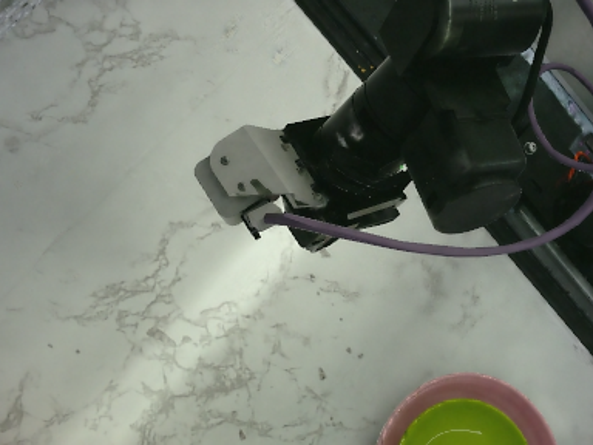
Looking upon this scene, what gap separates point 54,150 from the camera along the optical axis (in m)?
1.090

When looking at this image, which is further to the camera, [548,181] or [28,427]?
[548,181]

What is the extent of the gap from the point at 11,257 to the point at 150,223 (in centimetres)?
12.0

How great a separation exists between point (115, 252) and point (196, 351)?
10.6 centimetres

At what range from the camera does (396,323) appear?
3.965 feet

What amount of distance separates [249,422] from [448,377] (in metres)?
0.183

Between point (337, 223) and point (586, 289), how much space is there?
1.624ft

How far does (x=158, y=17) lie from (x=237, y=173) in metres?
0.341

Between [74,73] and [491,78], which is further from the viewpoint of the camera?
[74,73]

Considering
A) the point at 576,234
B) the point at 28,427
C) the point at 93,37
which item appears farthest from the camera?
the point at 576,234

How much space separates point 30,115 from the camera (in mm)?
1085

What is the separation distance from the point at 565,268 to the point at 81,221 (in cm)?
47.8

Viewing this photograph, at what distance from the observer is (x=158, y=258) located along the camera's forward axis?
1.117 meters

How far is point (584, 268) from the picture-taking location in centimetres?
129.8

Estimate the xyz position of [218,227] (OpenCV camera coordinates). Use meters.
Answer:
(-0.065, 0.005, 1.145)

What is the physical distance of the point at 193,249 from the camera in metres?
1.132

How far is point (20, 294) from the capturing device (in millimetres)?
1062

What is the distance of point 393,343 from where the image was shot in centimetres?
120.4

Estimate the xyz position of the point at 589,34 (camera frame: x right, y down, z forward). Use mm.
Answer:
(287, -184, 1344)

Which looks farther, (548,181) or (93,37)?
(548,181)

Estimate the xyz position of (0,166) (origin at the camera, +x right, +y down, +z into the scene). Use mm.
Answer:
(-232, -44, 1069)

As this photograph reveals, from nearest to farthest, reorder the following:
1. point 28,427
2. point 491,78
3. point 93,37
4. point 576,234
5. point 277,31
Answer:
point 491,78 → point 28,427 → point 93,37 → point 277,31 → point 576,234

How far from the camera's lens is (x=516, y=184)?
81.5cm
